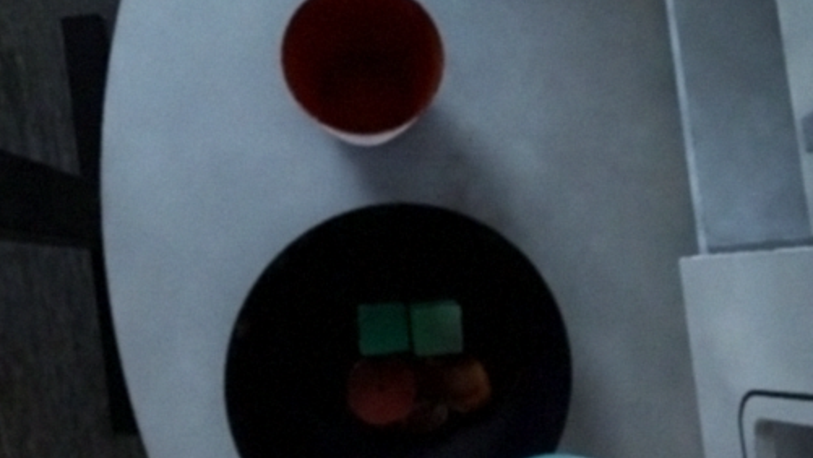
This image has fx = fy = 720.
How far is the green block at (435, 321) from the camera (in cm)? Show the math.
True span ≈ 2.8 cm
Edges: (434, 302), (438, 353)
Span in the image = sqrt((438 - 434)^2 + (353 - 302)^2) = 51 px
Distance = focal length * true span / span in the image = 720 * 2.8 / 51 = 39.5 cm
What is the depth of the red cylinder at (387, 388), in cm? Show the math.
True span ≈ 3.8 cm
Edges: (345, 388), (415, 388)
Span in the image = 415 - 345 = 70 px
Distance = focal length * true span / span in the image = 720 * 3.8 / 70 = 39.1 cm
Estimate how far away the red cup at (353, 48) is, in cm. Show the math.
True span ≈ 8.8 cm
Edges: (305, 0), (420, 115)
Span in the image = sqrt((420 - 305)^2 + (115 - 0)^2) = 163 px
Distance = focal length * true span / span in the image = 720 * 8.8 / 163 = 38.9 cm
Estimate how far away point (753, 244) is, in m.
0.321
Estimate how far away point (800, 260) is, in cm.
26.8
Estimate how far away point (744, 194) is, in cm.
37.1
